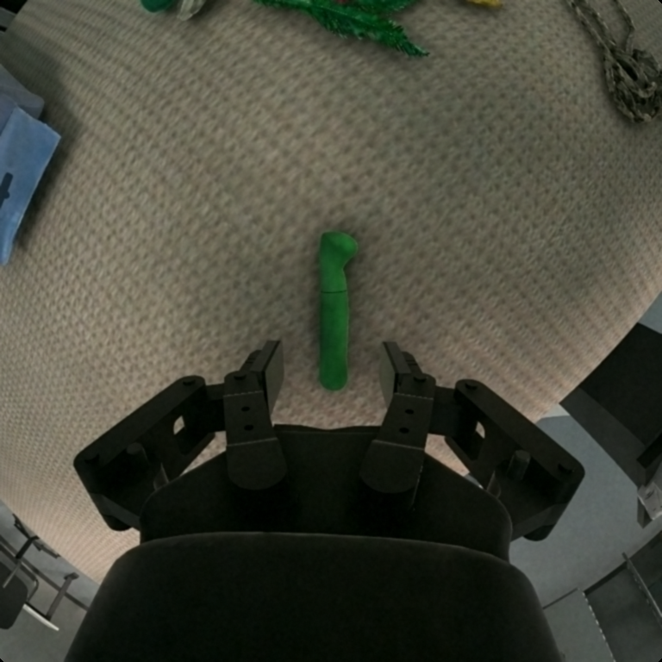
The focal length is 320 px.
With the gripper as reference, the feathered shuttlecock toy at x=384, y=32 sits to the right.
Measured along the approach axis, the fingertips are short of the feathered shuttlecock toy at x=384, y=32 by 0.005 m.
The spot at x=591, y=380 lies roughly 0.388 m from the fingertips.
The distance separating the spot at x=373, y=19 from the fingertips is 0.176 m.
Aiming the end effector at the feathered shuttlecock toy at x=384, y=32 requires, in the camera image, a move up.
